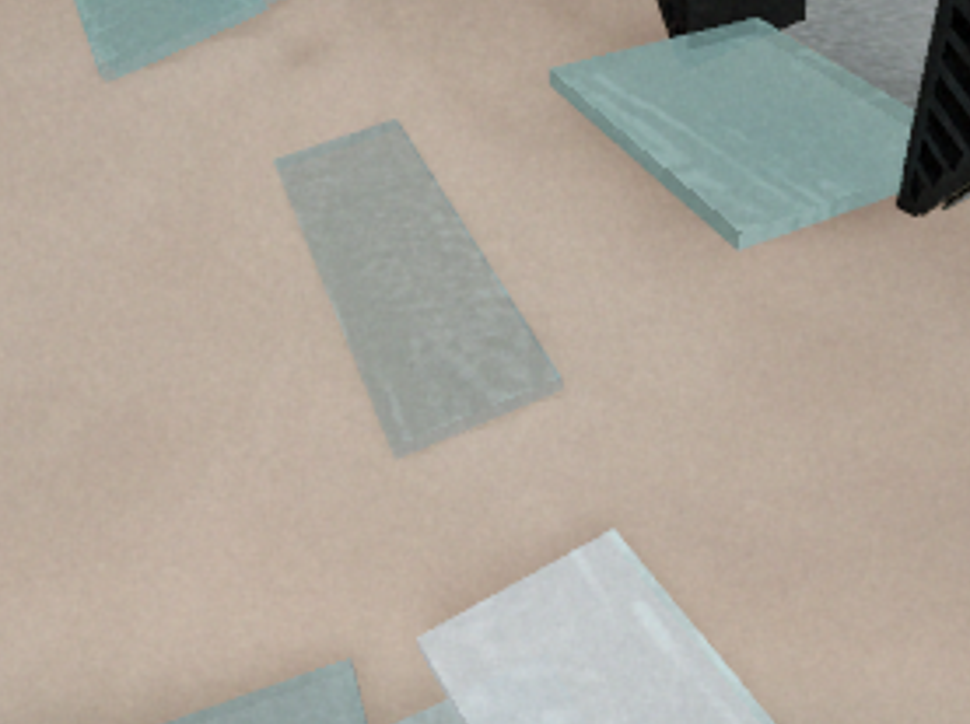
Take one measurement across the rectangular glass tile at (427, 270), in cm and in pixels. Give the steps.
Physical size ≈ 2.7 cm
Edges: (333, 310), (479, 249)
Size in the image = √((479 - 333)² + (310 - 249)²) = 158 px
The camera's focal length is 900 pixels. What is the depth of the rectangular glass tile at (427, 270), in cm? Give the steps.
Depth = focal length · physical size / size in the image = 900 · 2.7 / 158 = 15.4 cm
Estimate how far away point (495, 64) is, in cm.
20.8
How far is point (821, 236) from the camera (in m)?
0.155
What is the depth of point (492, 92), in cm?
20.0
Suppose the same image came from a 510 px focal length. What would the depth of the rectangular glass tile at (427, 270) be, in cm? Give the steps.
Depth = focal length · physical size / size in the image = 510 · 2.7 / 158 = 8.7 cm
